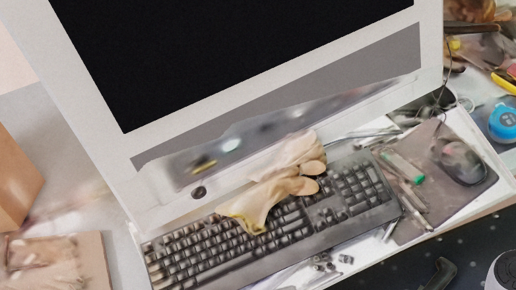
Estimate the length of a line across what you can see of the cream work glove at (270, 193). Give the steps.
Actual size ≈ 19.8 cm
Edges: (238, 222), (323, 147)
Size in the image = sqrt((323 - 238)^2 + (222 - 147)^2) = 113 px
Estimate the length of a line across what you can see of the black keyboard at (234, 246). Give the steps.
Actual size ≈ 43.7 cm
Edges: (150, 284), (386, 178)
Size in the image = sqrt((386 - 150)^2 + (284 - 178)^2) = 259 px
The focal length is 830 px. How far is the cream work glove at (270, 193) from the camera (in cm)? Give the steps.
Distance from the camera = focal length * actual size / size in the image = 830 * 19.8 / 113 = 145.4 cm
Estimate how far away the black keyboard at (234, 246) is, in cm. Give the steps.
Distance from the camera = focal length * actual size / size in the image = 830 * 43.7 / 259 = 140.0 cm
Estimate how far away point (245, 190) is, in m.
1.46
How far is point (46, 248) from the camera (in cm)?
154.0
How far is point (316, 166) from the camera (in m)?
1.44
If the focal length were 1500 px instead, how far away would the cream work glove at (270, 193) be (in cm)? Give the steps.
Distance from the camera = focal length * actual size / size in the image = 1500 * 19.8 / 113 = 262.8 cm
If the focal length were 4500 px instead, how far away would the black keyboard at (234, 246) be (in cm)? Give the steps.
Distance from the camera = focal length * actual size / size in the image = 4500 * 43.7 / 259 = 759.3 cm
